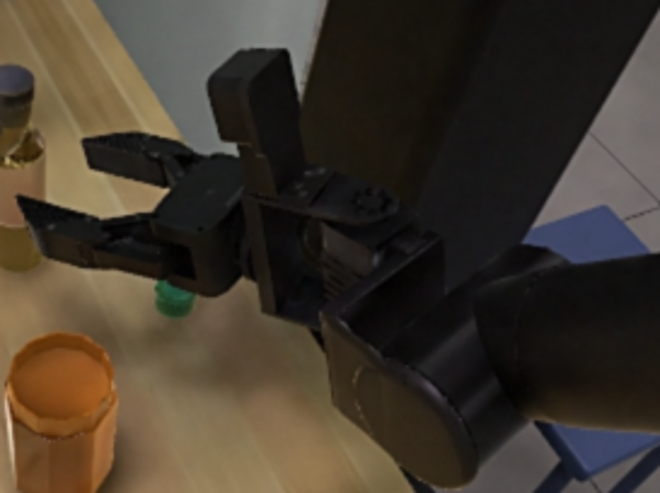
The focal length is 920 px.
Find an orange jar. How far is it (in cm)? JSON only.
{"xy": [71, 373], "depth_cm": 58.0}
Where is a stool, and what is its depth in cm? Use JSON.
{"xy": [576, 443], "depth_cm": 104.4}
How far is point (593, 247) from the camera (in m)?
1.25
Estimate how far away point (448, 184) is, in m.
0.67
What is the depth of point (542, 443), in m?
1.56
